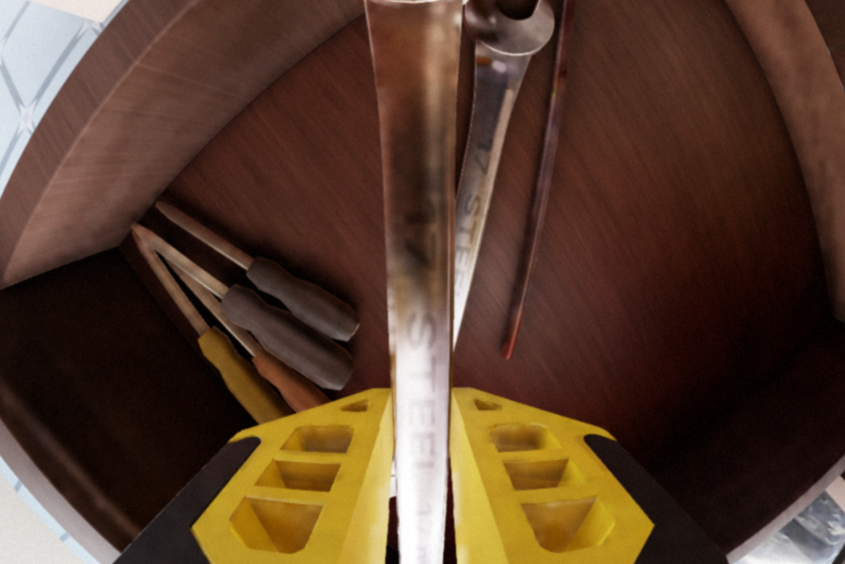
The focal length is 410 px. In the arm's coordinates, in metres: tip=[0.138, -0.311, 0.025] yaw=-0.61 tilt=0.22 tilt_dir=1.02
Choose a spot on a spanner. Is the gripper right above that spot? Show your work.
Spanner: pixel (500, 47)
Spot straight below the gripper: (422, 296)
Offset right in the image ≈ 0.033 m
Offset up in the image ≈ 0.106 m
Image right, in the arm's axes = (cos(yaw), sin(yaw)) = (cos(-0.61), sin(-0.61)) = (0.820, -0.573)
Image up, in the arm's axes = (-sin(yaw), cos(yaw)) = (0.573, 0.820)
Move = offset right × image right + offset up × image up = 0.033 × (0.820, -0.573) + 0.106 × (0.573, 0.820) = (0.088, 0.068) m
Target = tip + move = (0.138, -0.311) + (0.088, 0.068) = (0.226, -0.243) m
Distance to move = √(0.088² + 0.068²) = 0.111 m
Lined up (within 0.02 m)? 0.111 ≥ 0.02, so no
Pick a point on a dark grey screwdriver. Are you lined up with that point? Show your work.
Dark grey screwdriver: pixel (317, 301)
Spot straight below the gripper: (422, 296)
Offset right in the image ≈ -0.043 m
Offset up in the image ≈ 0.003 m
Image right, in the arm's axes = (cos(yaw), sin(yaw)) = (cos(-0.61), sin(-0.61)) = (0.820, -0.573)
Image up, in the arm's axes = (-sin(yaw), cos(yaw)) = (0.573, 0.820)
Move = offset right × image right + offset up × image up = -0.043 × (0.820, -0.573) + 0.003 × (0.573, 0.820) = (-0.034, 0.027) m
Target = tip + move = (0.138, -0.311) + (-0.034, 0.027) = (0.104, -0.284) m
Distance to move = √((-0.034)² + 0.027²) = 0.043 m
Lined up (within 0.02 m)? 0.043 ≥ 0.02, so no
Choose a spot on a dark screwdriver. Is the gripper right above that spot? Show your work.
Dark screwdriver: pixel (238, 300)
Spot straight below the gripper: (422, 296)
Offset right in the image ≈ -0.078 m
Offset up in the image ≈ 0.005 m
Image right, in the arm's axes = (cos(yaw), sin(yaw)) = (cos(-0.61), sin(-0.61)) = (0.820, -0.573)
Image up, in the arm's axes = (-sin(yaw), cos(yaw)) = (0.573, 0.820)
Move = offset right × image right + offset up × image up = -0.078 × (0.820, -0.573) + 0.005 × (0.573, 0.820) = (-0.061, 0.049) m
Target = tip + move = (0.138, -0.311) + (-0.061, 0.049) = (0.077, -0.262) m
Distance to move = √((-0.061)² + 0.049²) = 0.078 m
Lined up (within 0.02 m)? 0.078 ≥ 0.02, so no
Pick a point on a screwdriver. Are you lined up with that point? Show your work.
Screwdriver: pixel (226, 362)
Spot straight below the gripper: (422, 296)
Offset right in the image ≈ -0.092 m
Offset up in the image ≈ -0.026 m
Image right, in the arm's axes = (cos(yaw), sin(yaw)) = (cos(-0.61), sin(-0.61)) = (0.820, -0.573)
Image up, in the arm's axes = (-sin(yaw), cos(yaw)) = (0.573, 0.820)
Move = offset right × image right + offset up × image up = -0.092 × (0.820, -0.573) + (-0.026) × (0.573, 0.820) = (-0.090, 0.031) m
Target = tip + move = (0.138, -0.311) + (-0.090, 0.031) = (0.048, -0.280) m
Distance to move = √((-0.090)² + 0.031²) = 0.095 m
Lined up (within 0.02 m)? 0.095 ≥ 0.02, so no
